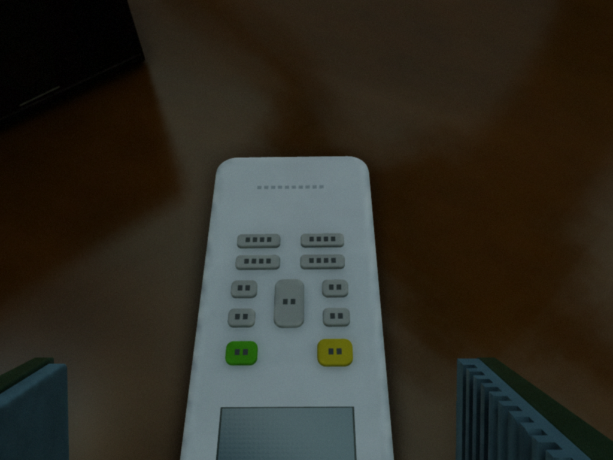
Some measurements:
* **distance camera to the white remote control located at 294,283:** 169 mm
* **depth to the spot at 276,351:** 158 mm
* **the spot at 179,442 z distance from camera:** 159 mm
* **the spot at 359,337 camera distance:** 160 mm
* **farther from camera (the spot at 27,312 vs the spot at 170,111):** the spot at 170,111
* **the spot at 2,244 z-depth:** 200 mm
* **the spot at 73,157 range from camera:** 224 mm
* **distance from the white remote control located at 294,283 to the spot at 2,244:** 111 mm
